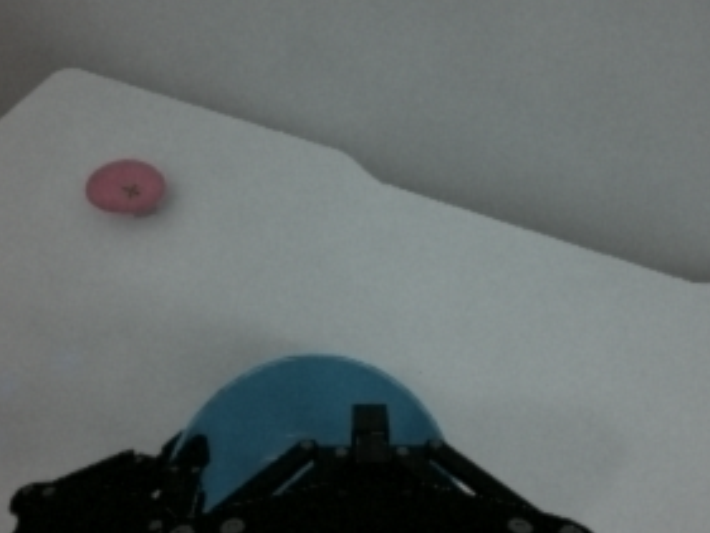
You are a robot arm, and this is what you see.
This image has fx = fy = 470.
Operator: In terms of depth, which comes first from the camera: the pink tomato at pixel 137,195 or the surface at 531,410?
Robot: The surface at 531,410
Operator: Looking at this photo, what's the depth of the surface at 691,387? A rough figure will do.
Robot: 37 cm
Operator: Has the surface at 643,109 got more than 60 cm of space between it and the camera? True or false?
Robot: False
